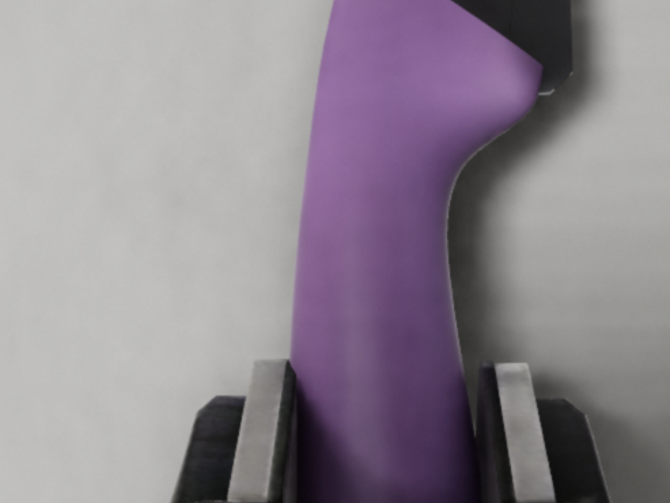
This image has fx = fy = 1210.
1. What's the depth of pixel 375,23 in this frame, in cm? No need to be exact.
around 17 centimetres
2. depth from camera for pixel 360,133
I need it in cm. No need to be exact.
around 17 centimetres
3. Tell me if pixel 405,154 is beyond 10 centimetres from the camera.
yes
